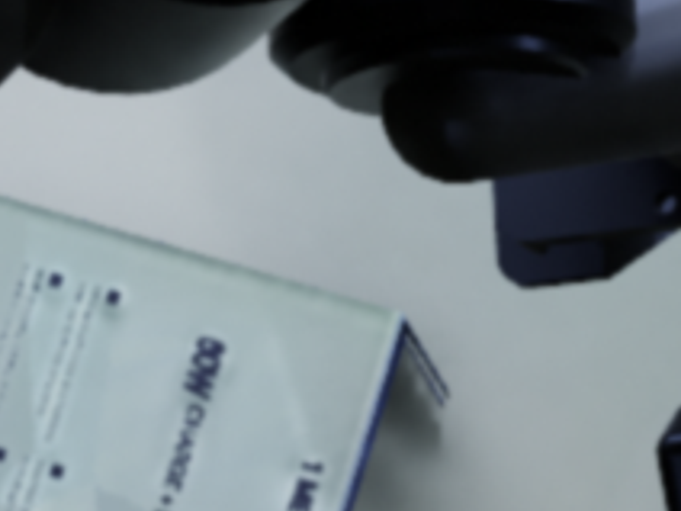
Checking: how far is the point at column 126, row 239 from my camera right now, in m?

~1.036 m.

whats closer to the camera the point at column 615, row 204 or the point at column 17, row 268

The point at column 615, row 204.

I'd like the distance from the camera to the box seen at column 200, row 441. Measure in m.

~1.025 m.

